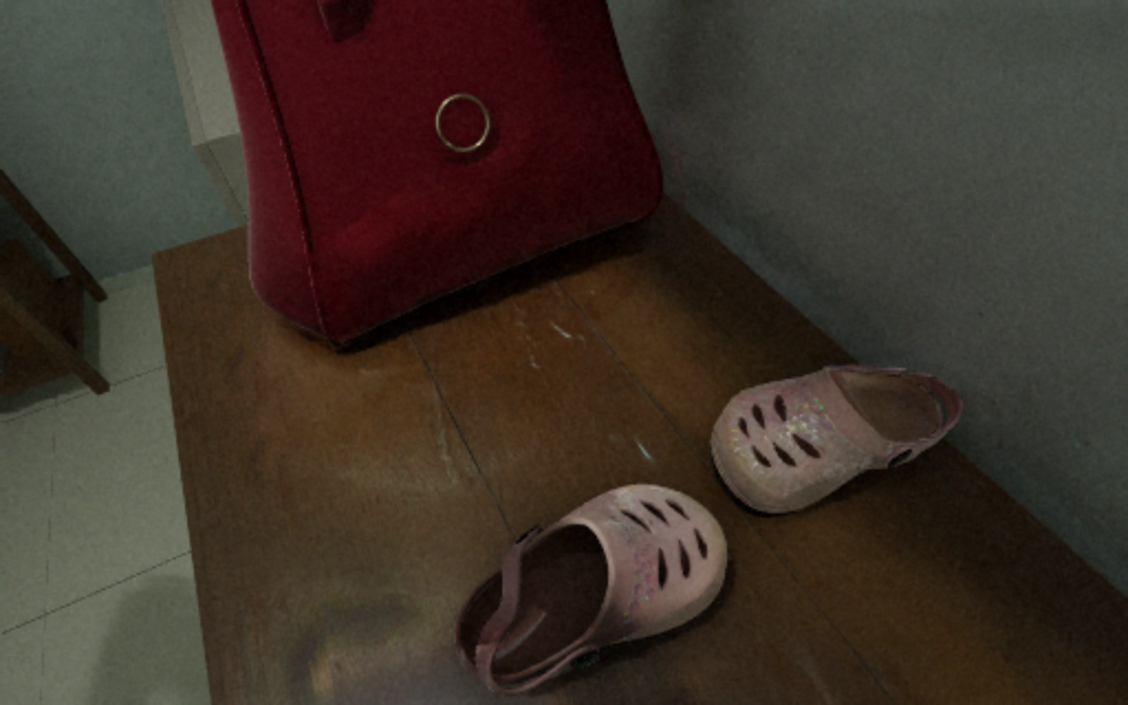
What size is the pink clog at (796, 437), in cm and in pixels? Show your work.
True size ≈ 15.9 cm
Endpoints: (715, 475), (934, 376)
Size in pixels = √((934 - 715)² + (475 - 376)²) = 240 px
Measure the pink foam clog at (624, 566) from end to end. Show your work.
True size ≈ 15.3 cm
Endpoints: (456, 640), (719, 525)
Size in pixels = √((719 - 456)² + (640 - 525)²) = 287 px
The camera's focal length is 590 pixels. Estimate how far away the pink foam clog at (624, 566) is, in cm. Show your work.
Depth = focal length · true size / size in pixels = 590 · 15.3 / 287 = 31.5 cm
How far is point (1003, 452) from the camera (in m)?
0.397
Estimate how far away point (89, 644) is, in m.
1.160
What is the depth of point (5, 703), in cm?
109.6
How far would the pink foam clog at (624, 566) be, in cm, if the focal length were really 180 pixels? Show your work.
Depth = focal length · true size / size in pixels = 180 · 15.3 / 287 = 9.6 cm
